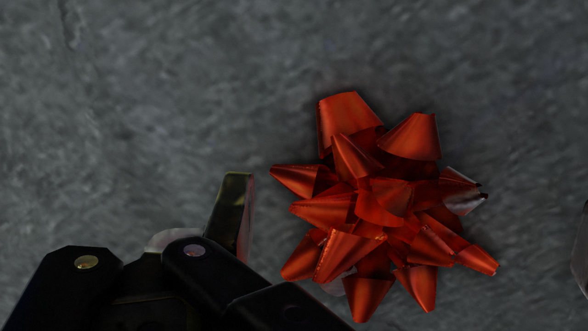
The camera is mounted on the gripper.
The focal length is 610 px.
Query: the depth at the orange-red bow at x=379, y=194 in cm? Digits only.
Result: 15.9
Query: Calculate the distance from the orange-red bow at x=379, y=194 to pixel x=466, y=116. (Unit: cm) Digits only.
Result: 4.2
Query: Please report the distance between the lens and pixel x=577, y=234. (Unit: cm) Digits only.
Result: 16.0
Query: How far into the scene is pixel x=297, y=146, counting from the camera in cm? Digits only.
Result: 18.6
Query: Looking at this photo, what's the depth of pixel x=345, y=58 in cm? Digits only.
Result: 17.4
